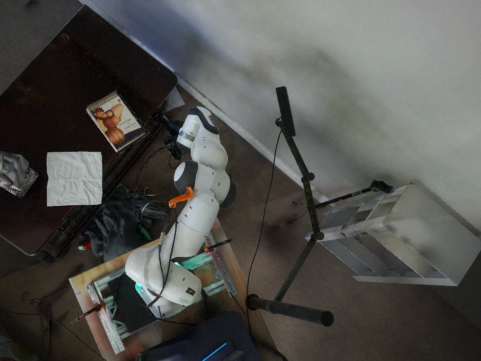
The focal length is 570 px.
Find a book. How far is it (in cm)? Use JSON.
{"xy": [108, 109], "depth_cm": 219.7}
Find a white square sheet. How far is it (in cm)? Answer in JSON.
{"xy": [79, 180], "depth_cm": 218.9}
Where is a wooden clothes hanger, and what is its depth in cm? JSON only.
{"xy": [42, 304], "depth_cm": 281.4}
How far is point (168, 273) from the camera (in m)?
1.767
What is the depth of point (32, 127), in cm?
218.4
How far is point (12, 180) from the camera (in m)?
1.896
